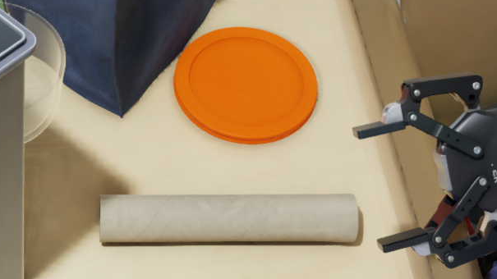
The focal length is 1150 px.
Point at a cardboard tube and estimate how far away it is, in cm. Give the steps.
Location: (205, 225)
Edges: (99, 217), (358, 217)
Size in the image = 358 - 99 = 259 px
True size ≈ 25.1 cm
Depth = focal length × true size / size in the image = 1150 × 25.1 / 259 = 111.4 cm
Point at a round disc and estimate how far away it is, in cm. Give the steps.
Location: (277, 87)
Edges: (173, 85), (317, 85)
Size in the image = 317 - 173 = 144 px
True size ≈ 15.7 cm
Depth = focal length × true size / size in the image = 1150 × 15.7 / 144 = 125.4 cm
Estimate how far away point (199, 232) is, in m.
1.110
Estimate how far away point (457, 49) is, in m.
1.520
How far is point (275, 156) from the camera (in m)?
1.215
